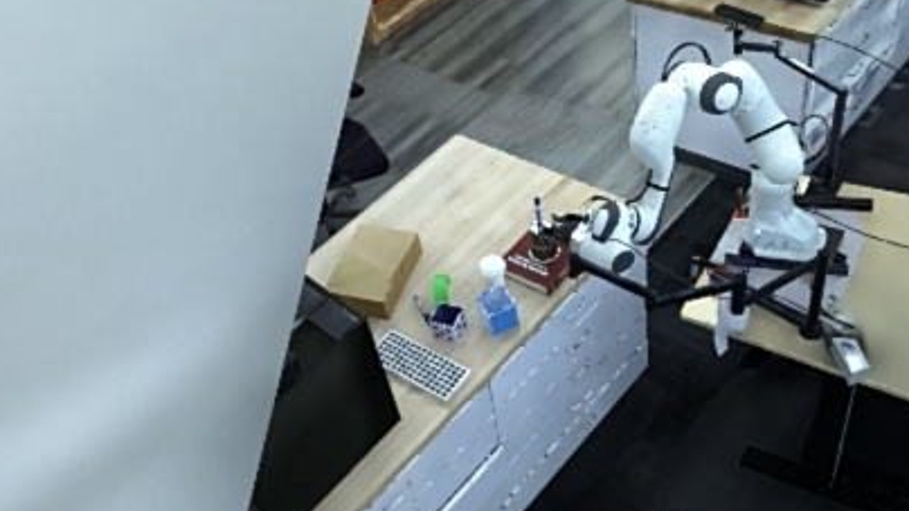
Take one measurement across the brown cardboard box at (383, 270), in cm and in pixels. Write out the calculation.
Physical size ~ 22.9 cm
Endpoints: (344, 251), (407, 282)
Apparent size = sqrt((407 - 344)**2 + (282 - 251)**2) = 70 px
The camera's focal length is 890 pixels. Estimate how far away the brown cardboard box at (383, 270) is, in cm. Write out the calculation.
Distance from the camera = focal length * physical size / apparent size = 890 * 22.9 / 70 = 291.2 cm
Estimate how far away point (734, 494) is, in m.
3.019
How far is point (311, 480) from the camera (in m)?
2.237
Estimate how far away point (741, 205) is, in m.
2.773
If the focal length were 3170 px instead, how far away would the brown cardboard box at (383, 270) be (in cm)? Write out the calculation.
Distance from the camera = focal length * physical size / apparent size = 3170 * 22.9 / 70 = 1037.0 cm
